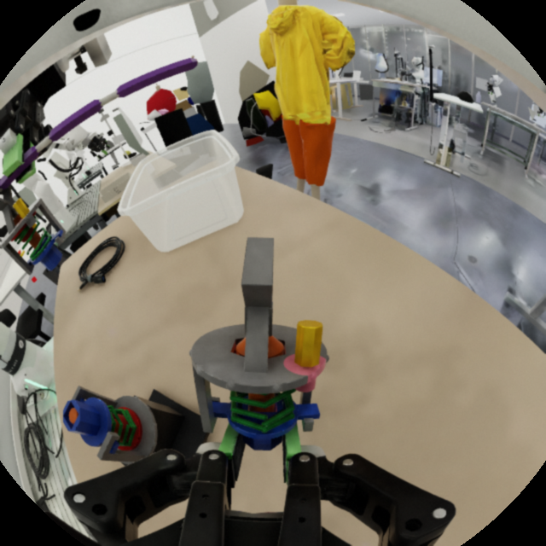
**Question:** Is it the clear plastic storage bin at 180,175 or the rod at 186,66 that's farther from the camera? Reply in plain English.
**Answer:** Checking the clear plastic storage bin at 180,175 against the rod at 186,66, the farther from the camera turns out to be the clear plastic storage bin.

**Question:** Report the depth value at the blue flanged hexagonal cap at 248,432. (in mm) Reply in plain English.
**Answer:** The blue flanged hexagonal cap at 248,432 appears at a camera distance of 91 millimeters.

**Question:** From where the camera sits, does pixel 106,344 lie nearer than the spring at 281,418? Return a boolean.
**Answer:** False

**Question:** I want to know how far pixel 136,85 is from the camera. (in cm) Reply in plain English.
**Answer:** Pixel 136,85 sits 11.7 centimeters from the camera.

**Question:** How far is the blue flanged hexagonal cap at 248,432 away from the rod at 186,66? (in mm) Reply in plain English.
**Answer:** The blue flanged hexagonal cap at 248,432 and the rod at 186,66 are 263 millimeters apart.

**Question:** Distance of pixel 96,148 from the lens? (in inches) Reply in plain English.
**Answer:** Pixel 96,148 lies at roughly 41.6 inches from the camera.

